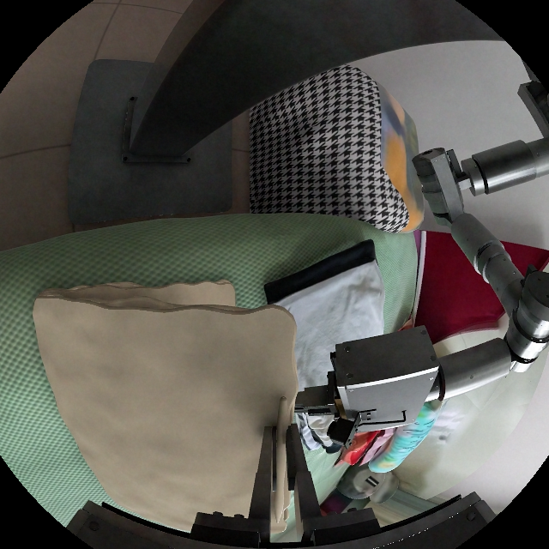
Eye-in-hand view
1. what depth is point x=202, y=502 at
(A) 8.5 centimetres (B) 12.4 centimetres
(B) 12.4 centimetres
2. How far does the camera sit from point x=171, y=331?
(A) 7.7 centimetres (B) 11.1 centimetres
(B) 11.1 centimetres
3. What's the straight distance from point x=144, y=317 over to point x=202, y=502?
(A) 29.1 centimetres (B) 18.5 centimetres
(B) 18.5 centimetres
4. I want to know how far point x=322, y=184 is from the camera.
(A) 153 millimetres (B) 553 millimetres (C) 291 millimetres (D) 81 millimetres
(B) 553 millimetres
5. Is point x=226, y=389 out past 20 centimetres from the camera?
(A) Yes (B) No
(B) No
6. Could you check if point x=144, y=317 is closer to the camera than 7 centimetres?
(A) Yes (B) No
(B) No
